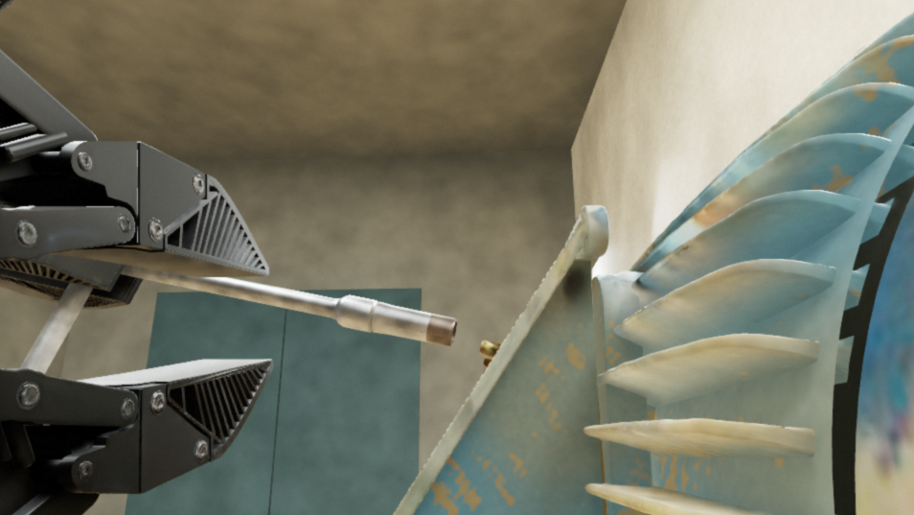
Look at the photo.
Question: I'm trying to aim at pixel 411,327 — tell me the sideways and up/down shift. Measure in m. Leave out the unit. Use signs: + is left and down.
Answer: -0.061, +0.004

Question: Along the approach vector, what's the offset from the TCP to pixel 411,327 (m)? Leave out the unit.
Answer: 0.022

